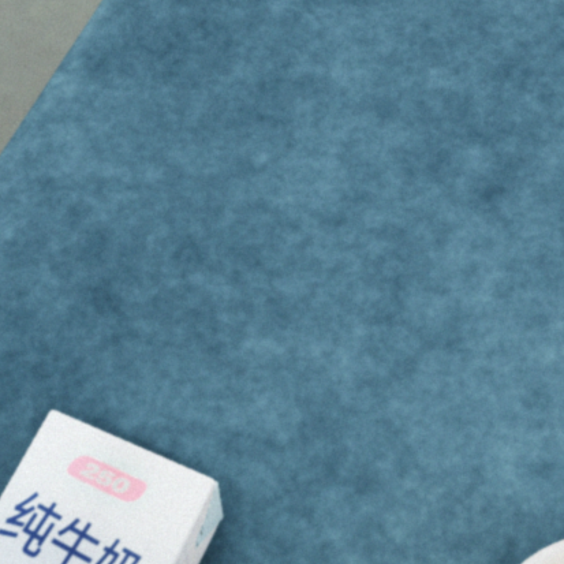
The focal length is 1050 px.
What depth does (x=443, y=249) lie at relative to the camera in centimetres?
43.6

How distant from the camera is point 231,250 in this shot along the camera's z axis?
436 mm

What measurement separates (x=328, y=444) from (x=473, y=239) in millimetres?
108

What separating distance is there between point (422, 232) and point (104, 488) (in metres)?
0.177

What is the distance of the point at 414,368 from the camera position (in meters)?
0.409

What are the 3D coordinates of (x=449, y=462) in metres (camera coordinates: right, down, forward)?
(0.063, 0.067, 0.390)

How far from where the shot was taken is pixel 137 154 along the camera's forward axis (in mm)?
460

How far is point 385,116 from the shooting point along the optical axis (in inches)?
18.50

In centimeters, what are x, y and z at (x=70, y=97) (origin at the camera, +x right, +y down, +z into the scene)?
(-9.4, -8.0, 47.6)

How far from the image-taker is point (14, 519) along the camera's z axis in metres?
0.334

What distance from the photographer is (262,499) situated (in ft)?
1.253

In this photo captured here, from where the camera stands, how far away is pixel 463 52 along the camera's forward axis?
0.487m

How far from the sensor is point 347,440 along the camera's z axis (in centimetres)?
39.4

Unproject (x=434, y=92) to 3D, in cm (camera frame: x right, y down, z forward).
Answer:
(6.6, -8.0, 47.6)

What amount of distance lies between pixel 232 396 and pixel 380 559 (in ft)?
0.277
